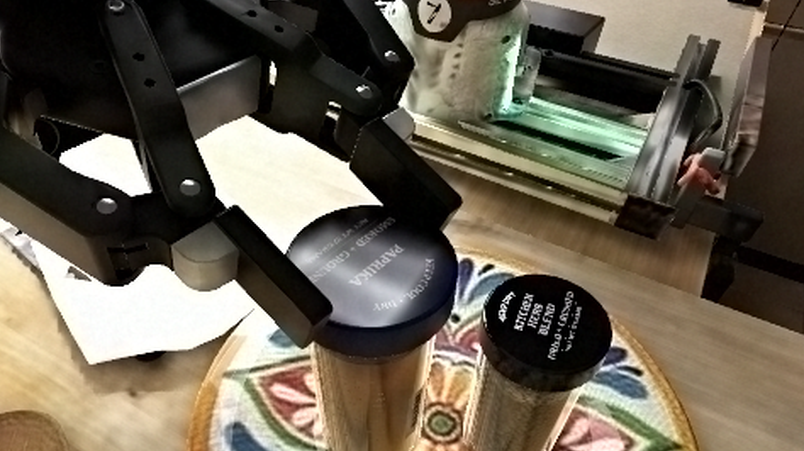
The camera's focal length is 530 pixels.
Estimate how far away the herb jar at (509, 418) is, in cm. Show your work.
True size ≈ 4.3 cm
Edges: (468, 404), (557, 436)
Size in pixels = √((557 − 468)² + (436 − 404)²) = 95 px
Distance from the camera = focal length × true size / size in pixels = 530 × 4.3 / 95 = 24.0 cm
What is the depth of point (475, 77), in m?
0.524
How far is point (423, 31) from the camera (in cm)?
50.1
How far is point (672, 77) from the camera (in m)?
0.620
